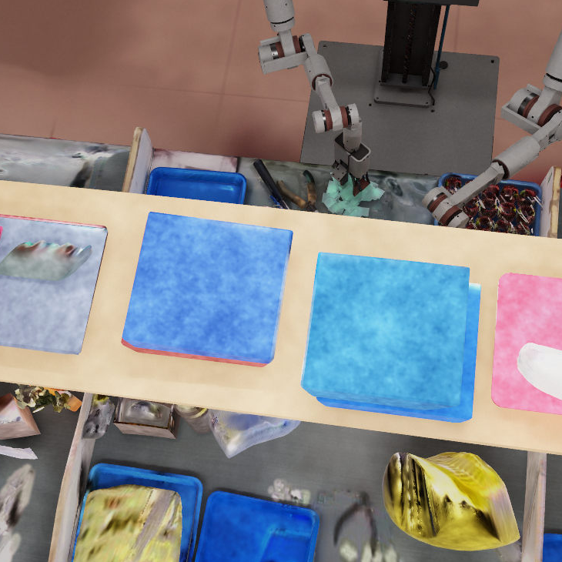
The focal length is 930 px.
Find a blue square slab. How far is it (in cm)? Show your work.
Location: (218, 286)
Opposite edges: (134, 278), (283, 297)
Size in pixels = sqrt((283 - 134)**2 + (297 - 278)**2) = 150 px
Actual size ~ 24.6 cm
Depth = focal length * actual size / size in pixels = 930 * 24.6 / 150 = 152.5 cm
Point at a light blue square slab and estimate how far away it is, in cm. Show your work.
Location: (368, 326)
Opposite edges: (308, 323), (464, 340)
Size in pixels = sqrt((464 - 308)**2 + (340 - 323)**2) = 157 px
Actual size ~ 24.5 cm
Depth = focal length * actual size / size in pixels = 930 * 24.5 / 157 = 145.1 cm
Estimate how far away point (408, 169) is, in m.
2.732
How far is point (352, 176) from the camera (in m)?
2.180
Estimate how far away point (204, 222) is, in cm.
157.2
